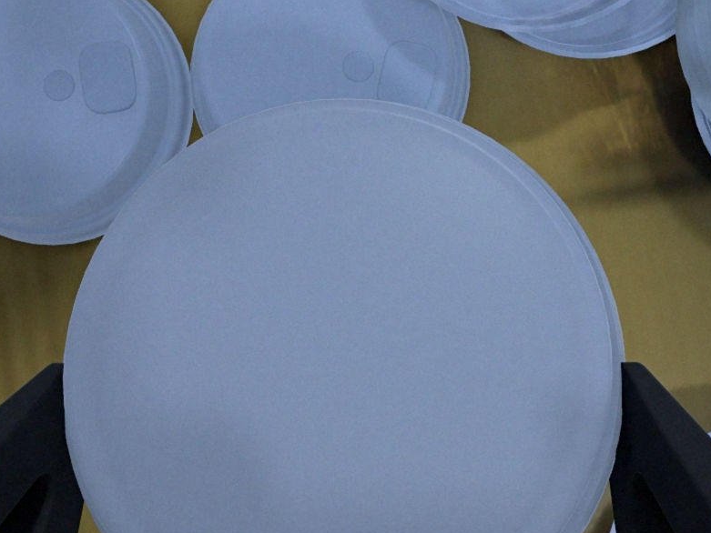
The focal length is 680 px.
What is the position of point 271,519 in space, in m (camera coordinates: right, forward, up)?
(-0.010, 0.084, -0.031)

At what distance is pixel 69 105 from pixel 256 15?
0.189ft

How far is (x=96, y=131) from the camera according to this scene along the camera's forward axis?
0.193 metres

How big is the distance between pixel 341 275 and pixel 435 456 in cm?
2.6

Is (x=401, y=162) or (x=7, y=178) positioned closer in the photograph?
(x=401, y=162)

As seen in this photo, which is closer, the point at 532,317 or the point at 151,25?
the point at 532,317

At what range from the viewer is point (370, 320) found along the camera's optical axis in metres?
0.088

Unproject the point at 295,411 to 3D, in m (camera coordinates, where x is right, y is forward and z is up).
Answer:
(-0.007, 0.087, -0.018)

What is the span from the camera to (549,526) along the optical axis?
0.267 ft

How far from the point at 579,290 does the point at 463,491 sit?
0.029 meters

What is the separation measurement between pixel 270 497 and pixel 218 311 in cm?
2.4

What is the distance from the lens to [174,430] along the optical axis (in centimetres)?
8.7

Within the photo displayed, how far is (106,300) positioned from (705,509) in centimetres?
7.5

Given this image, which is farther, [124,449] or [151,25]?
[151,25]

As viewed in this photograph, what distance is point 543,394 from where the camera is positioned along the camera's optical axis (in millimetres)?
85

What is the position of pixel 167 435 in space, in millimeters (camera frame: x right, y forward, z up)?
(-23, 87, -21)

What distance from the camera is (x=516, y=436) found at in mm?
84

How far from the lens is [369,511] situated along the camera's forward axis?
0.084 metres

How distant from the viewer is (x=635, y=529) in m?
0.090

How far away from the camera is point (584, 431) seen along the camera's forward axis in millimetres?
83
